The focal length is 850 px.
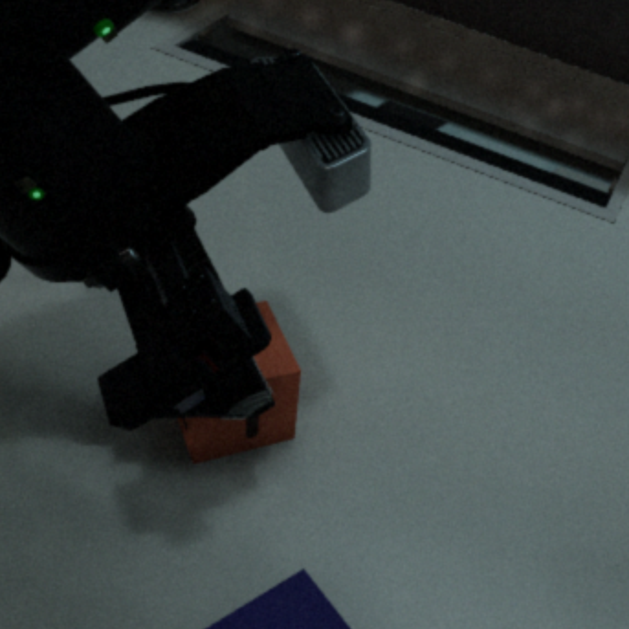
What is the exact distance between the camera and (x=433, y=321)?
0.496m

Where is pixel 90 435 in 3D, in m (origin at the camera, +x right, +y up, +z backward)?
(-0.101, -0.057, -0.420)

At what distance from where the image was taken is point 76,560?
372 mm

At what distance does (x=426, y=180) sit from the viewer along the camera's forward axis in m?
0.604

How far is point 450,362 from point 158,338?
0.222 meters

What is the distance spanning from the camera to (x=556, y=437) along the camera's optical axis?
0.436 metres

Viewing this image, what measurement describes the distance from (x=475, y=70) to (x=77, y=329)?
1.293ft

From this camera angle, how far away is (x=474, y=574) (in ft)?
1.227

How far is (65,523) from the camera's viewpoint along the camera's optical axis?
0.385 m

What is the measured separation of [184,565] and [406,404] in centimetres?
14.0

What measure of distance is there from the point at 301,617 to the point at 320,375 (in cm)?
17.2

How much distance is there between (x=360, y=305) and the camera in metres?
0.501

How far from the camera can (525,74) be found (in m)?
0.670

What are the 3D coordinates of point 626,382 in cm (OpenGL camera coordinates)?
(18.2, -3.9, -47.0)

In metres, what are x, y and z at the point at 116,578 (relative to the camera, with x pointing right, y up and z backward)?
(-0.079, -0.109, -0.367)

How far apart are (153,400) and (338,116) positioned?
119mm

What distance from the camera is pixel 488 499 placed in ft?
1.327
